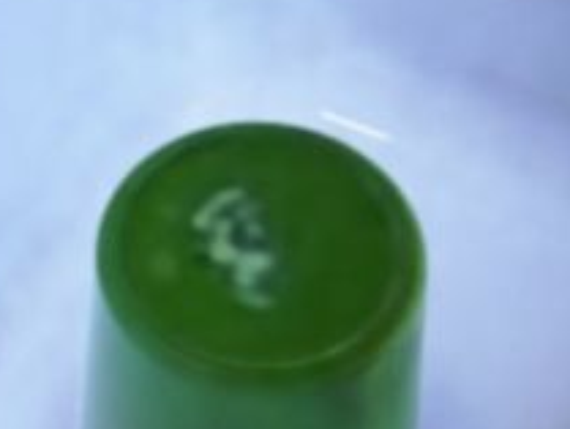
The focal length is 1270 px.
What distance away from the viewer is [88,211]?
0.339 metres

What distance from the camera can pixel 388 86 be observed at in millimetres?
359

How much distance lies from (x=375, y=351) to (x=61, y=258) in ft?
0.478

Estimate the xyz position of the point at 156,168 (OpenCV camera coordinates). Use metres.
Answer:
(-0.023, -0.008, 0.224)

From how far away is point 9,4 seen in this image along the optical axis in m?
0.302

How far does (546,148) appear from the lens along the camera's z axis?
348 millimetres

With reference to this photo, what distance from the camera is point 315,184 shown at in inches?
8.87

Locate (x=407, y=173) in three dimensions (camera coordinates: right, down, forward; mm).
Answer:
(34, -11, 354)

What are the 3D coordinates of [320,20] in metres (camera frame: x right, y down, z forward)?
(0.010, -0.054, 0.359)

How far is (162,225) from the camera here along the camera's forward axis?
0.218 metres

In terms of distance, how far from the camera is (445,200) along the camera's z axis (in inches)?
13.79

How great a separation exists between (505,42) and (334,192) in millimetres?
130

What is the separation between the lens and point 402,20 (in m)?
0.349

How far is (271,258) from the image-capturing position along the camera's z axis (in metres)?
0.215

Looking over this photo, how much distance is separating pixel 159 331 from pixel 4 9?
127 mm

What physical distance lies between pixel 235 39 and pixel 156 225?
154 millimetres
